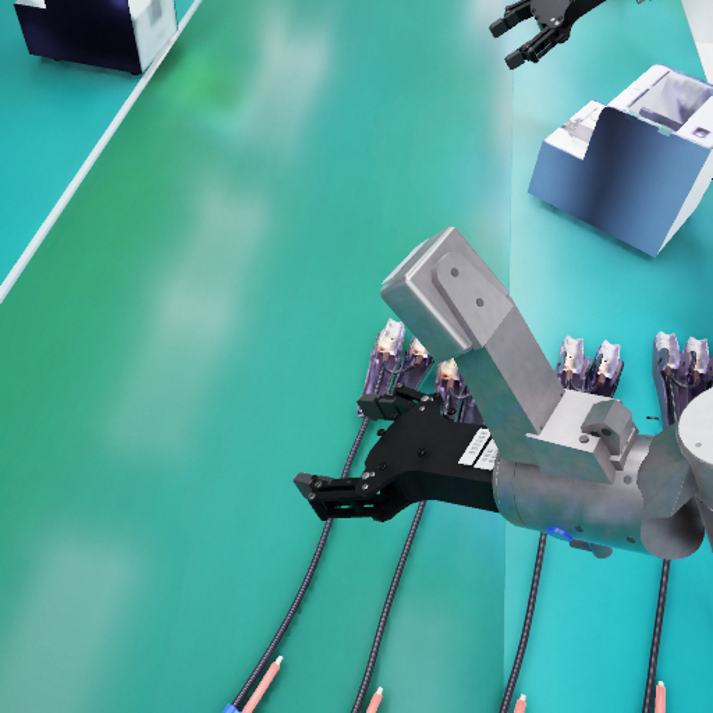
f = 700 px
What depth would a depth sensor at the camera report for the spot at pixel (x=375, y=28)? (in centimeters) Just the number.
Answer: 113
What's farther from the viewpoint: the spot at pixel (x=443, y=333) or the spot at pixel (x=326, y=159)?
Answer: spot at pixel (x=326, y=159)
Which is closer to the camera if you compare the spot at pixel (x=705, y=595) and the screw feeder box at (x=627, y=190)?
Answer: spot at pixel (x=705, y=595)
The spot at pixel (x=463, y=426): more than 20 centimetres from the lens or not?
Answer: yes
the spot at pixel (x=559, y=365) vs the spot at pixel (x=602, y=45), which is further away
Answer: spot at pixel (x=602, y=45)
